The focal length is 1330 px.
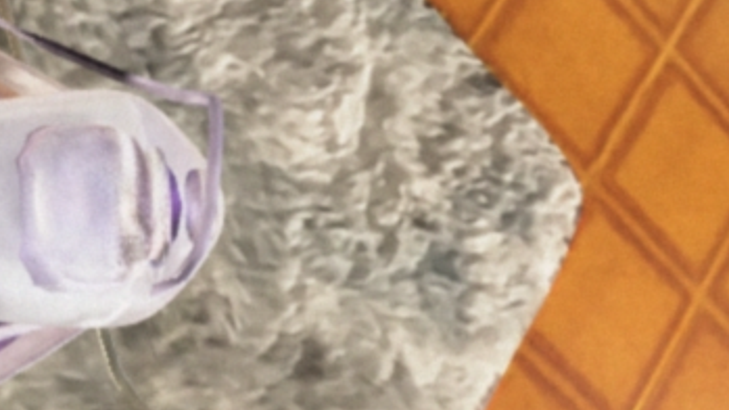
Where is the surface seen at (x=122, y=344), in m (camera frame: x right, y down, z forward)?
(-0.212, 0.122, 1.147)

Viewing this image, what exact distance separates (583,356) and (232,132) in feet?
1.593

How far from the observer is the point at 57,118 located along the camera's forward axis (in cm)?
18.7

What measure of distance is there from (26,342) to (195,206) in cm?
5.5

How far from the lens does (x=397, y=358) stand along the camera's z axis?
1299mm

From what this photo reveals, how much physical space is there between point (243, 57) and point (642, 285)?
553mm

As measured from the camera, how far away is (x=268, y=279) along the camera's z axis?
4.037 feet

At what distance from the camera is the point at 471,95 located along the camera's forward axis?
1.376 meters

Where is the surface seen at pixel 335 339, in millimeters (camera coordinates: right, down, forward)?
(-28, 128, 1263)

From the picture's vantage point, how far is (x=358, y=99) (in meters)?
1.302

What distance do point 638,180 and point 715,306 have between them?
0.180 m

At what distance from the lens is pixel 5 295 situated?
175mm

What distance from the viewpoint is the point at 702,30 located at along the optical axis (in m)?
1.601

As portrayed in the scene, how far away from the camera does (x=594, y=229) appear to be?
1483 millimetres

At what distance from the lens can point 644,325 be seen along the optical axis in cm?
150.9

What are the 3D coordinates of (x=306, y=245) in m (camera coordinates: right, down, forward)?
(-0.056, 0.039, 1.255)
